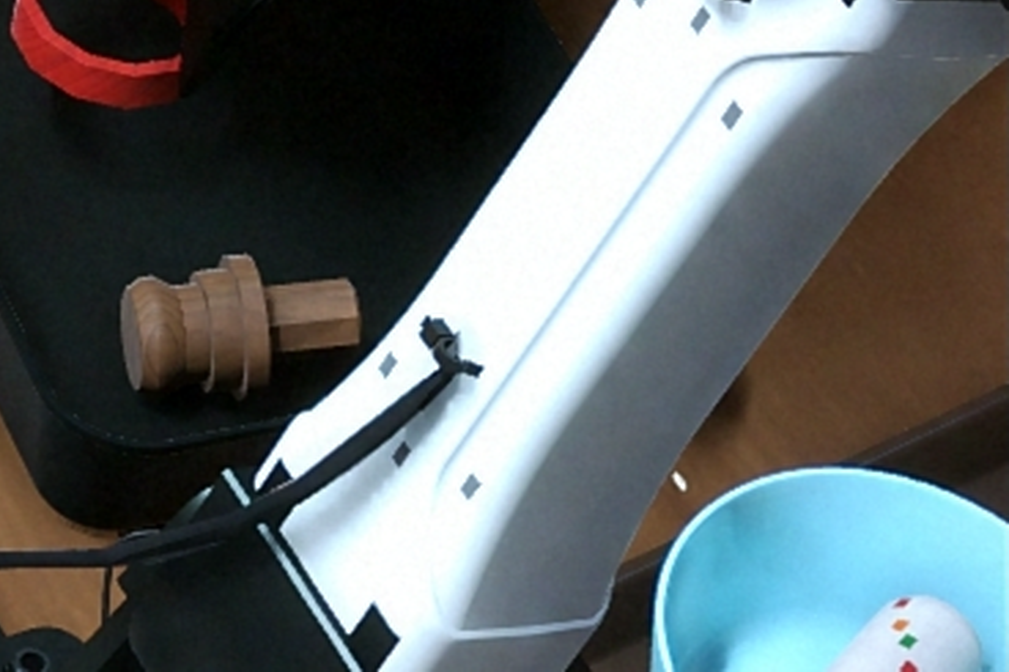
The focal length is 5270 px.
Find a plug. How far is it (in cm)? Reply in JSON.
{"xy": [234, 325], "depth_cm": 132.5}
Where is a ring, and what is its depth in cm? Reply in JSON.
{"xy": [130, 78], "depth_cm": 135.7}
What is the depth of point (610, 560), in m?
1.066
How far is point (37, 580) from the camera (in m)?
1.299
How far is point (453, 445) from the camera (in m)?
1.037
